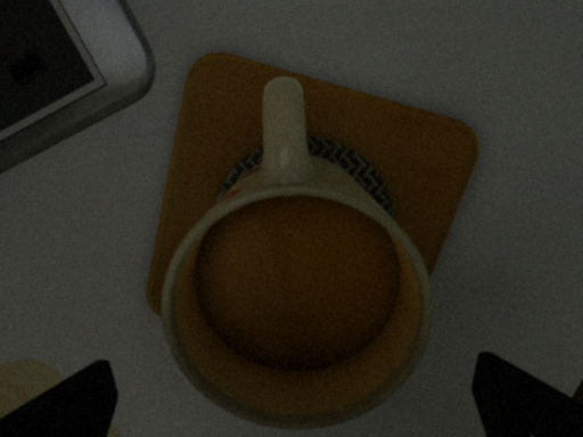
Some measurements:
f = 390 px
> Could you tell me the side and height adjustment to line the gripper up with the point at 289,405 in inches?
0.0 inches to the left and 1.2 inches down, roughly.
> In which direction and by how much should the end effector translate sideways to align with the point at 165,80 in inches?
That's 2.5 inches to the left.
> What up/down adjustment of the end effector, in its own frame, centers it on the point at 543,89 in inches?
The point at 543,89 is 2.5 inches up.
